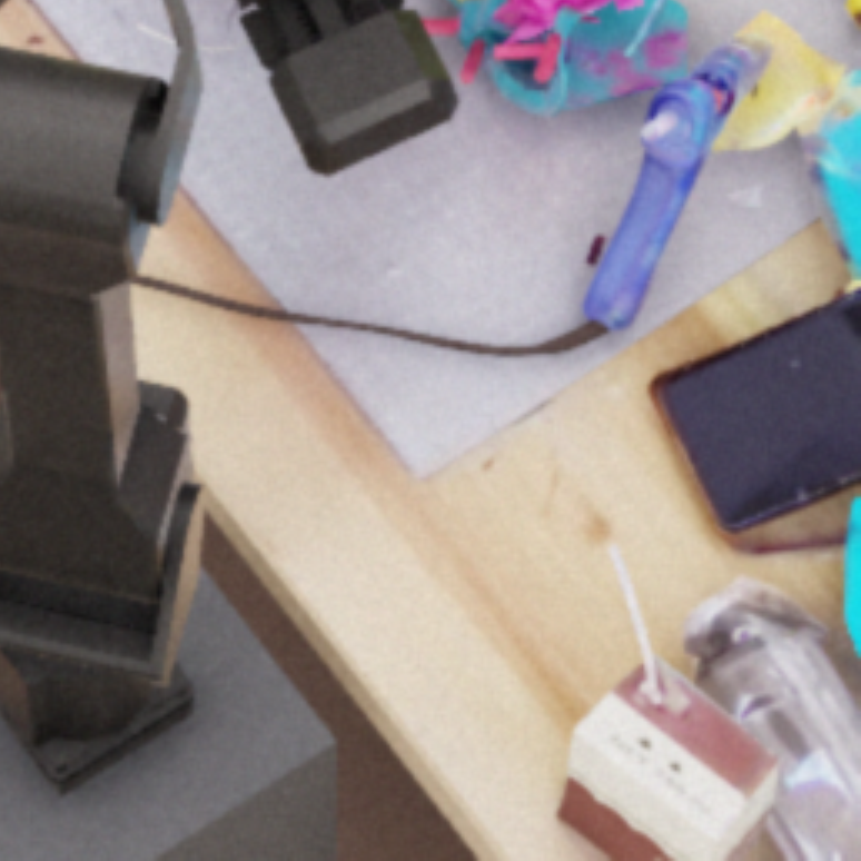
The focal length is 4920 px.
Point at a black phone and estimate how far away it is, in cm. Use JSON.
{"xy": [772, 462], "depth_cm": 189.2}
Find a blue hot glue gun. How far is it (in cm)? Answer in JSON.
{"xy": [679, 155], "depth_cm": 189.3}
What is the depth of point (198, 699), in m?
1.876
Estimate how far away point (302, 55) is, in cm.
184.2
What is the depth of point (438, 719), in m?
1.864
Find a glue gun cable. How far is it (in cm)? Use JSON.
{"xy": [595, 332], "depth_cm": 192.9}
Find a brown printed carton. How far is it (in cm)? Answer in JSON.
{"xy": [702, 792], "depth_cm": 175.5}
